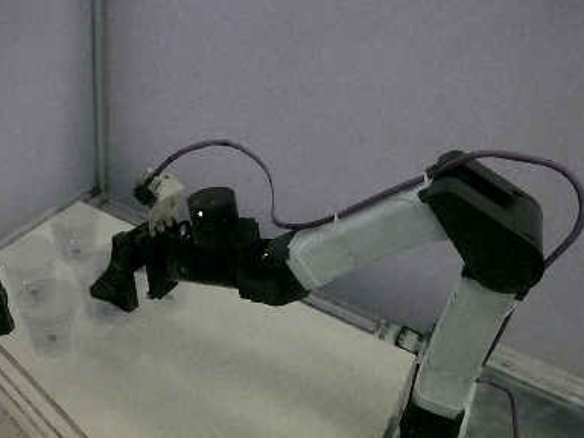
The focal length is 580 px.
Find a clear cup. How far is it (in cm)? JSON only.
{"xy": [37, 306], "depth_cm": 86.0}
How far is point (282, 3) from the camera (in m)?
0.899
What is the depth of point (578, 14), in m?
0.726
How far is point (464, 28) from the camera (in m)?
0.794
